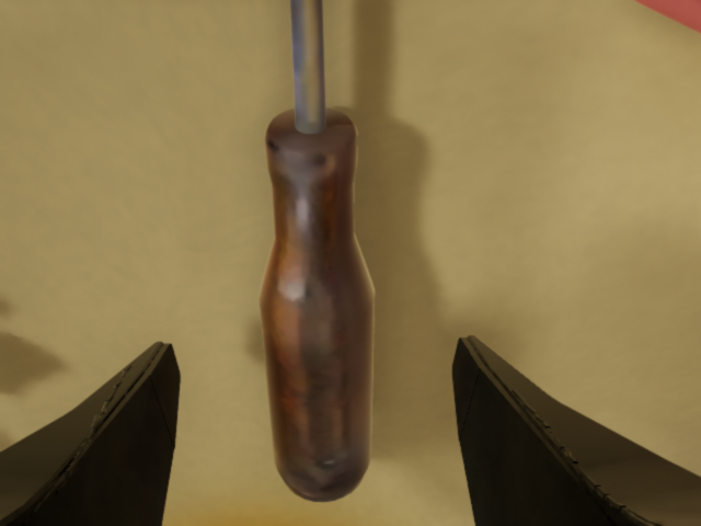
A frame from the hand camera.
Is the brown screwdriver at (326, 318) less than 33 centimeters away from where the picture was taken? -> yes
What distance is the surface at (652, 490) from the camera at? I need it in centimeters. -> roughly 8.3 centimeters
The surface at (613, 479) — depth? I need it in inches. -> roughly 3.4 inches
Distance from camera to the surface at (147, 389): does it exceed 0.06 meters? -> yes
